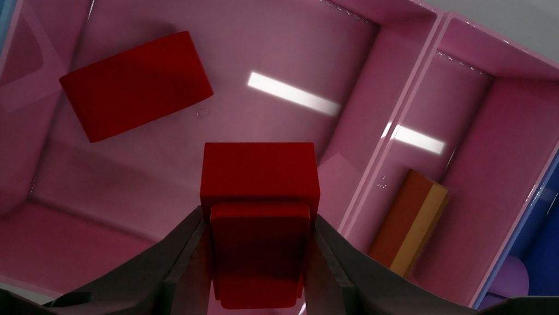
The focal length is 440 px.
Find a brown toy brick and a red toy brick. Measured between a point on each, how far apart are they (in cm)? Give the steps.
Brown toy brick: pixel (412, 225), depth ≈ 23.4 cm
Red toy brick: pixel (263, 255), depth ≈ 12.8 cm
Difference in the image plane ≈ 7.7 cm
Depth difference = 23.4 - 12.8 = 10.6 cm
Total distance = √(difference in the image plane² + depth difference²) = √(7.7² + 10.6²) = 13.1 cm
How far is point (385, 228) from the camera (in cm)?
26.0
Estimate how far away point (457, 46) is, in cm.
22.0
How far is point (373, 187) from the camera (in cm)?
26.1
